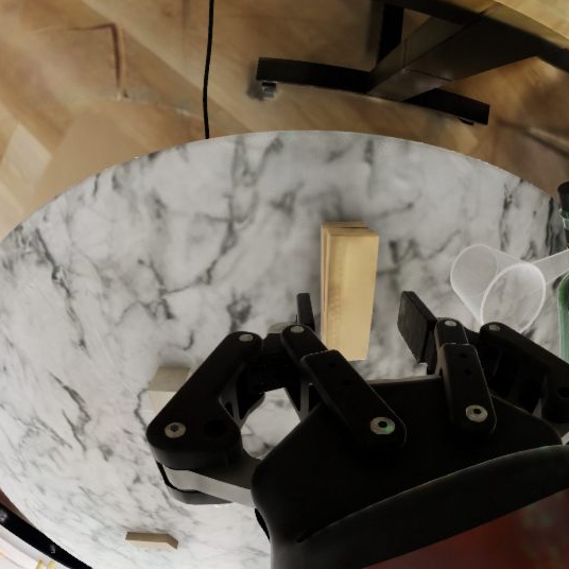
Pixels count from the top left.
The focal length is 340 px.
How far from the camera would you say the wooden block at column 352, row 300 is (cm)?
17.6 cm
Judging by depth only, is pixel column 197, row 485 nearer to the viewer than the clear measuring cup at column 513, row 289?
Yes
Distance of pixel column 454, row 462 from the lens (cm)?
6.4 cm
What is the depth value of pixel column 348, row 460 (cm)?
6.9 cm
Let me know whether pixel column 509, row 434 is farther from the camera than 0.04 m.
Yes
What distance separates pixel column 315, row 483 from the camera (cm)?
6.3 cm
